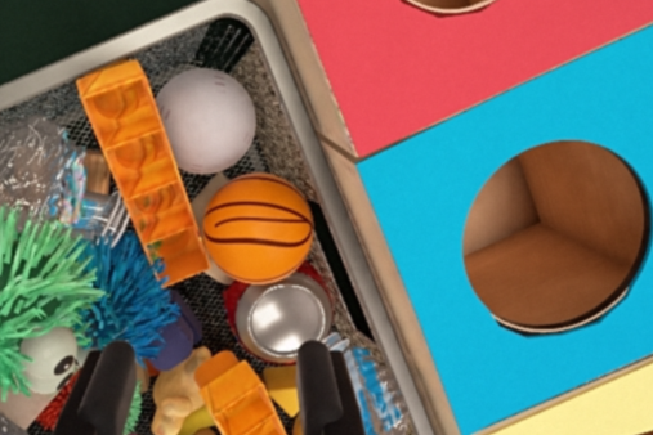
Pointing the TCP at the grey mesh bin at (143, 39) means moving it in the image up.
Pointing the TCP at the spot at (629, 99) means moving it in the image up.
Measured at the fingertips, my distance to the orange toy basketball @ (260, 238) is 0.132 meters.
